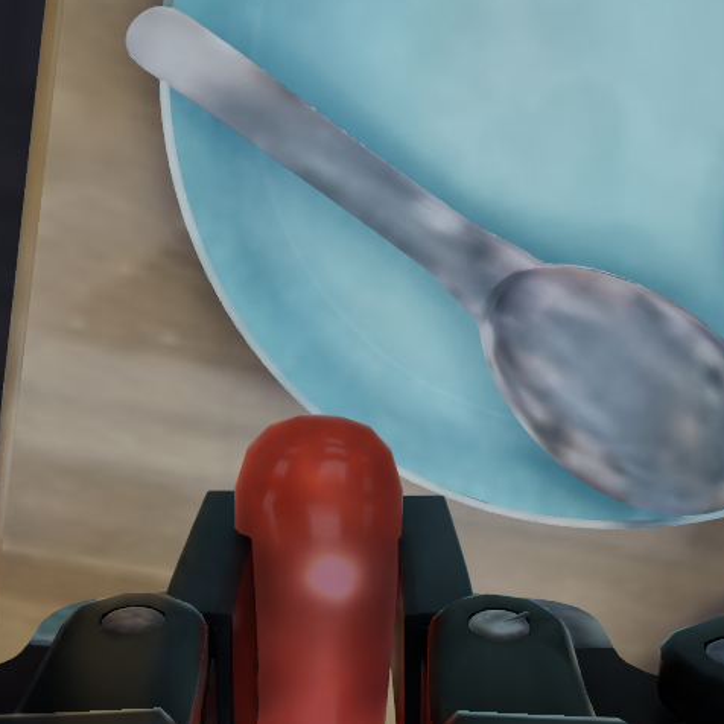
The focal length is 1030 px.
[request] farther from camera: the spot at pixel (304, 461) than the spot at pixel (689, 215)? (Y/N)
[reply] N
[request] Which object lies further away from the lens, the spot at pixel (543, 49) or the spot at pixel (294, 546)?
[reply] the spot at pixel (543, 49)
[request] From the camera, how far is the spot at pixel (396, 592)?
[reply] 4.7 inches
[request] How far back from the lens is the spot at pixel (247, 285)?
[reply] 8.6 inches
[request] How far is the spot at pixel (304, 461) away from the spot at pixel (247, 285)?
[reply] 4.5 inches
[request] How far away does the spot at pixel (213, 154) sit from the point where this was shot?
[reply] 8.5 inches
